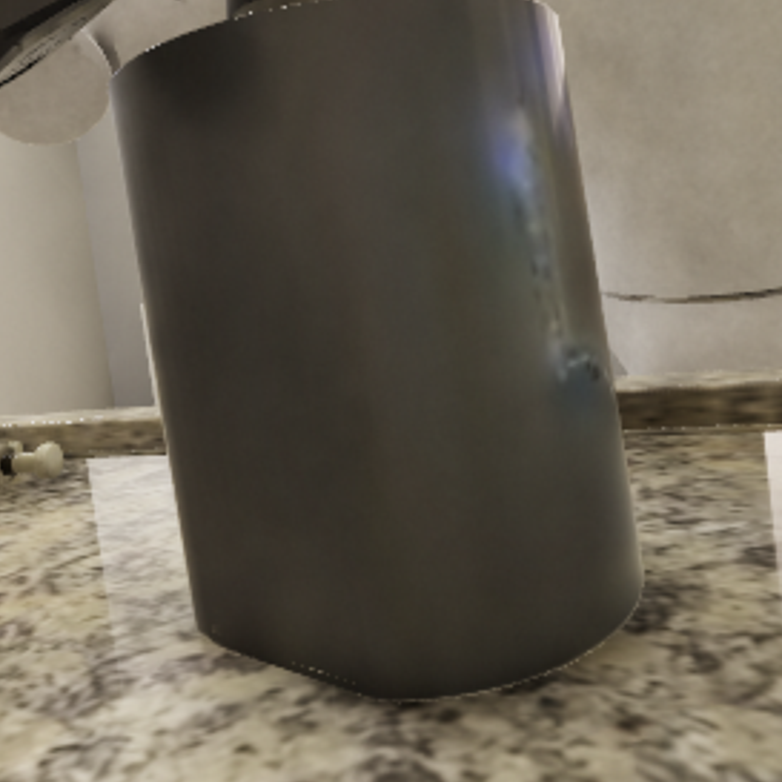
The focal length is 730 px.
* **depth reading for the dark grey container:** 163 millimetres
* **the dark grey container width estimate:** 120 millimetres
